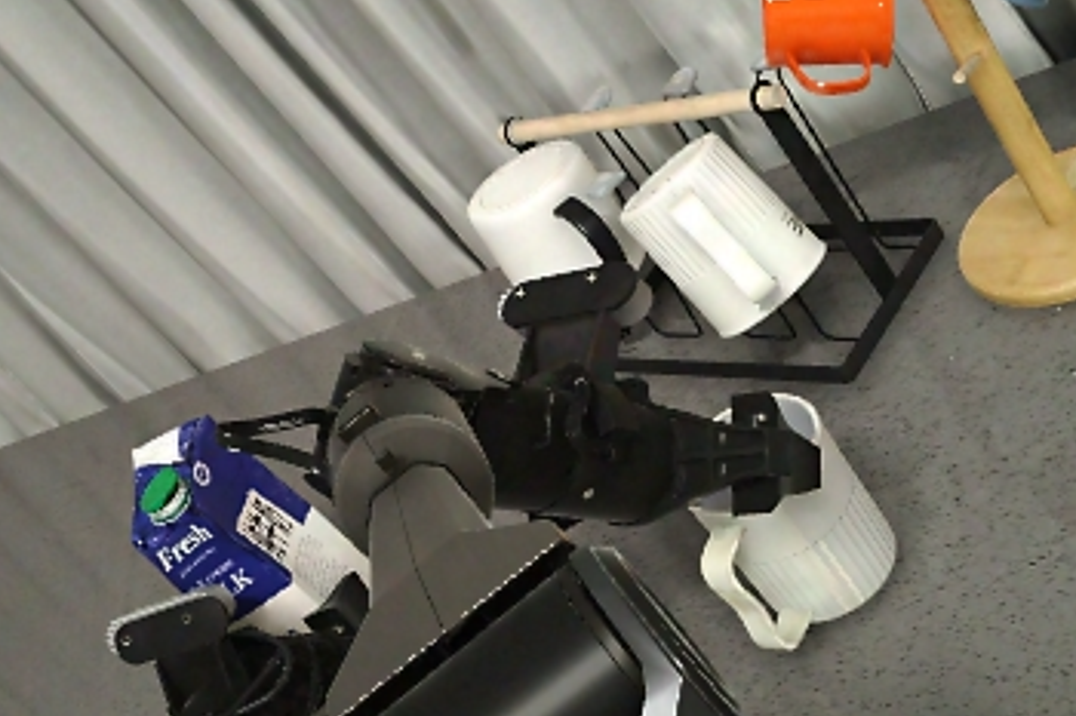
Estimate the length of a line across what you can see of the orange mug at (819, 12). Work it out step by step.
Real size ≈ 6.7 cm
Edge pixels: (763, 12), (893, 12)
Size in pixels = 893 - 763 = 130 px
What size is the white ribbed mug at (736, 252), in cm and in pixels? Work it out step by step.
Real size ≈ 10.9 cm
Edge pixels: (658, 171), (783, 301)
Size in pixels = √((783 - 658)² + (301 - 171)²) = 180 px
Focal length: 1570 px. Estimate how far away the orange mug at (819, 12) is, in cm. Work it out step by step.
Distance = focal length · real size / size in pixels = 1570 · 6.7 / 130 = 80.9 cm
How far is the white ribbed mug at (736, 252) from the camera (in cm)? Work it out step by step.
Distance = focal length · real size / size in pixels = 1570 · 10.9 / 180 = 95.1 cm
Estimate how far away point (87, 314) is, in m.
1.579
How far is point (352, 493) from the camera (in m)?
0.547
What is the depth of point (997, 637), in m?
0.750
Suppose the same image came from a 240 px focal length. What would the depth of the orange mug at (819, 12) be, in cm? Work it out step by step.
Distance = focal length · real size / size in pixels = 240 · 6.7 / 130 = 12.4 cm
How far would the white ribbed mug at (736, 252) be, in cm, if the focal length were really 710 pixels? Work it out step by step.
Distance = focal length · real size / size in pixels = 710 · 10.9 / 180 = 43.0 cm
